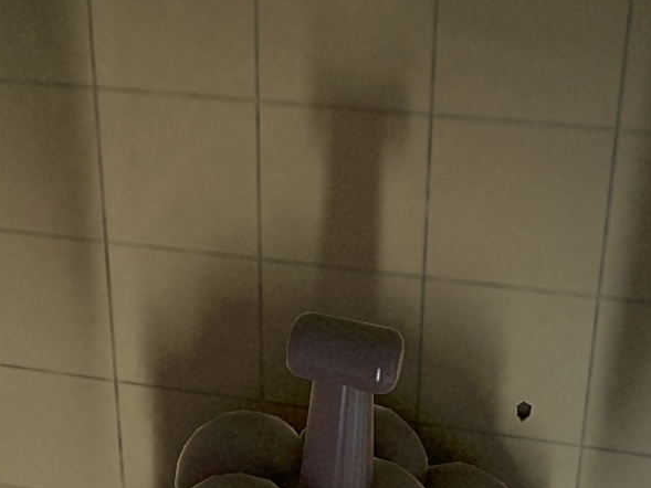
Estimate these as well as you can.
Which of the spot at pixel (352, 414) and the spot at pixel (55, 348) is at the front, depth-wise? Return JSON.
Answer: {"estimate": "spot at pixel (352, 414)"}
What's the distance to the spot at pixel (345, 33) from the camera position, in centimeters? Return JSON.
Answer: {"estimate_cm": 17.5}
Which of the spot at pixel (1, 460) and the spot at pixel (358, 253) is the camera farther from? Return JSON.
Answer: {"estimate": "spot at pixel (1, 460)"}
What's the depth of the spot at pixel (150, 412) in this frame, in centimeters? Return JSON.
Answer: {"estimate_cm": 21.0}
